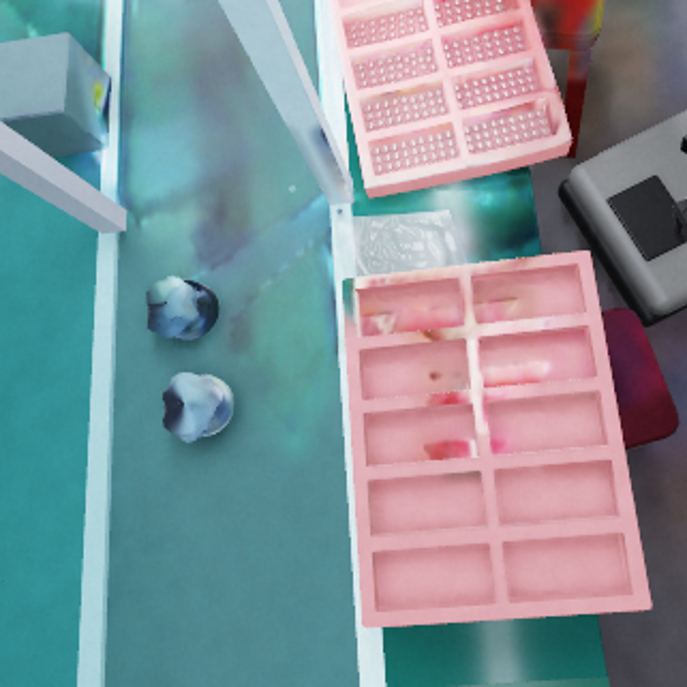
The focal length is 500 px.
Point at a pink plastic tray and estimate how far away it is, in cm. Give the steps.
Location: (495, 86)
Opposite edges: (345, 83), (541, 42)
Span in pixels = √((541 − 345)² + (83 − 42)²) = 200 px
True span ≈ 31.2 cm
Depth = focal length × true span / span in pixels = 500 × 31.2 / 200 = 78.0 cm
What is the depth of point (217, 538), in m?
0.70
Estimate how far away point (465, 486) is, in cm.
59.1
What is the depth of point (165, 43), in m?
0.88
